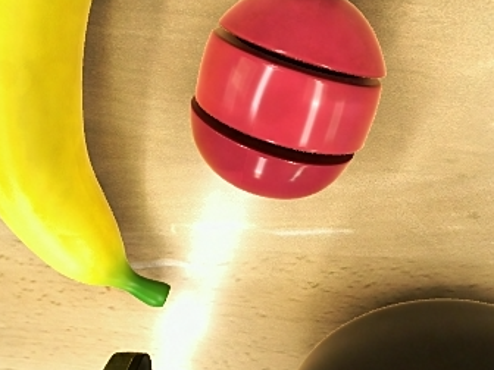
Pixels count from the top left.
The distance from the camera to the red radish at (285, 9) comes out to 11.1 cm.
Centering the claw on the yellow banana at (24, 30) means moving it 8.2 cm to the left and 7.5 cm up.
The gripper's remaining advance to be level with the yellow banana at (24, 30) is 3.4 cm.
In the gripper's forward direction, the gap from the tips to the point at (27, 28) measures 3.5 cm.
The red radish at (285, 9) lies to the gripper's left.
Compared with the jaws, the point at (27, 28) is off to the left.
The vertical component of the red radish at (285, 9)'s offset from the gripper axis, in the wrist image, is 7.9 cm up.
